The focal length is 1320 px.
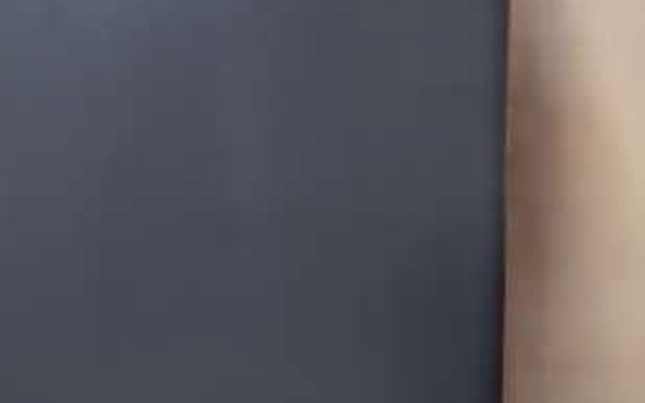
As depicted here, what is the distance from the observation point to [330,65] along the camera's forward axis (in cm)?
6.1

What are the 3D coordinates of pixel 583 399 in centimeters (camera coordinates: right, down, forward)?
(2.4, 1.8, 12.2)

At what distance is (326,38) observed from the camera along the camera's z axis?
6.1 centimetres

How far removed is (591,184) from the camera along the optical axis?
0.394ft

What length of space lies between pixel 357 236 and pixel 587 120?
62 mm

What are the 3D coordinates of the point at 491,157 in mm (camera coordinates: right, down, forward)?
(8, -2, 63)

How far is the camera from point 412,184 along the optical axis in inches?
2.46

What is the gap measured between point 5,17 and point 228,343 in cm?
1.9

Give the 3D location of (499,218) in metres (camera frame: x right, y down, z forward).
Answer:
(0.008, 0.001, 0.064)

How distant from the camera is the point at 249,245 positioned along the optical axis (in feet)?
0.204

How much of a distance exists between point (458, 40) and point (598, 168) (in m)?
0.061

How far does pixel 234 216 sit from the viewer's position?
6.2cm

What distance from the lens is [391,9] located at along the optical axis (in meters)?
0.061

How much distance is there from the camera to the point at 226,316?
0.063m

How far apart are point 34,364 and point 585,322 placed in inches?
2.73

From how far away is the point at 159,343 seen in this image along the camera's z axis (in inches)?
2.47
